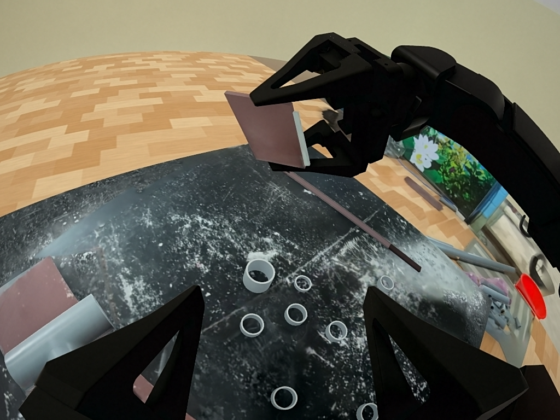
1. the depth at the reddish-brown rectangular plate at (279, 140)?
Around 187 mm
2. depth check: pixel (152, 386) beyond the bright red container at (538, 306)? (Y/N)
N
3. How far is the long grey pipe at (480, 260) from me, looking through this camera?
Around 724 mm
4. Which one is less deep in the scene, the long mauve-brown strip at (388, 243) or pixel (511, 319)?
The long mauve-brown strip at (388, 243)
